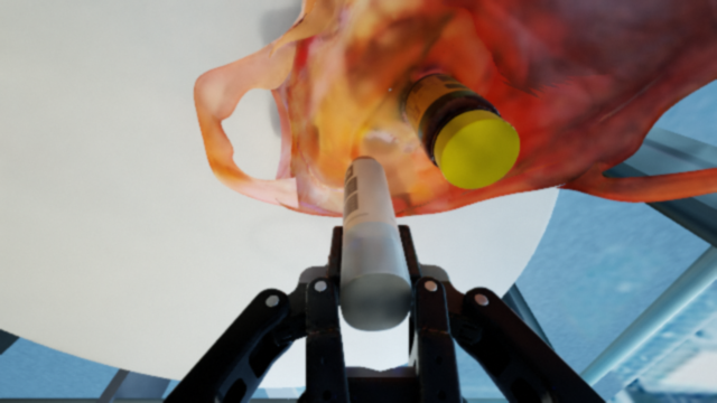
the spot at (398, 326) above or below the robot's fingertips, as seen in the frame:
Below.
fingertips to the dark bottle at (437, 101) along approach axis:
5 centimetres.
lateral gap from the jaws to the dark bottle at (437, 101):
4 centimetres right.
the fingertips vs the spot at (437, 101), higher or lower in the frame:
Lower.
